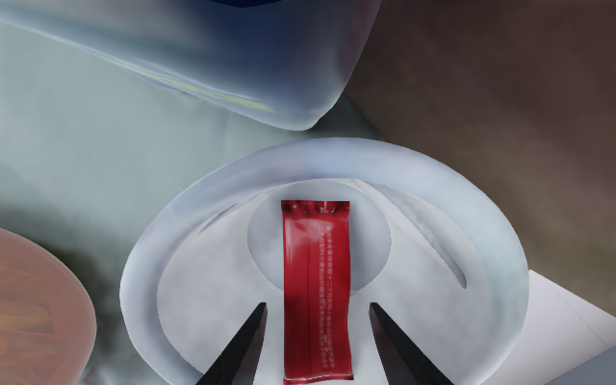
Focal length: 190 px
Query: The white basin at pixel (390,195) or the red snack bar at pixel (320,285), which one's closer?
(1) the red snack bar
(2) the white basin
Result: 2
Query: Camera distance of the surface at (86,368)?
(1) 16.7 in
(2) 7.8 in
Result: 2
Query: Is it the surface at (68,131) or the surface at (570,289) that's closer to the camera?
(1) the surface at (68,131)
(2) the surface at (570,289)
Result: 2
